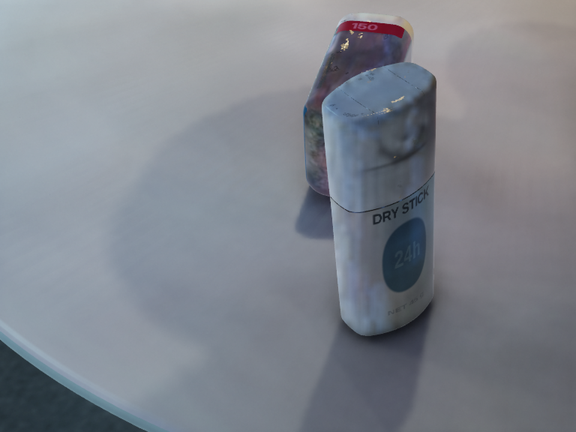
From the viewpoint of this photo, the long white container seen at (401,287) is 16.9 inches away.
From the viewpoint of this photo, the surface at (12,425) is 69.1 inches away.
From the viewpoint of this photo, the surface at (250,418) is 16.3 inches away.
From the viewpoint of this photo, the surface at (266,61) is 24.5 inches away.
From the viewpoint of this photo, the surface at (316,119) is 18.9 inches away.
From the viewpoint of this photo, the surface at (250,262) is 19.1 inches away.
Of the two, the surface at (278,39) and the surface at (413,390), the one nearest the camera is the surface at (413,390).
